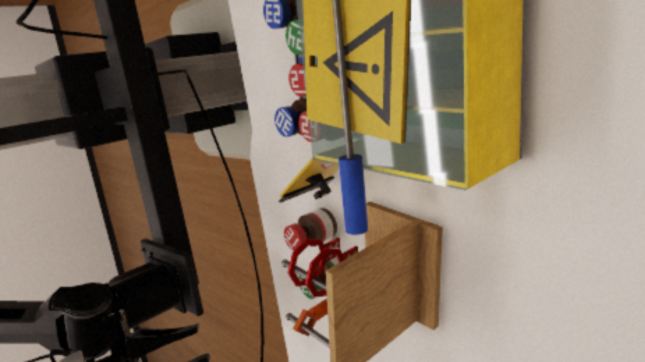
The camera is separated from the yellow box at <485, 103> by 313 millimetres.
Of the red octagonal ring at <318, 293> and the sign at <375, 112>, the one sitting further away is the red octagonal ring.
The range from the camera to the wooden stand at <369, 283> is 424 millimetres.
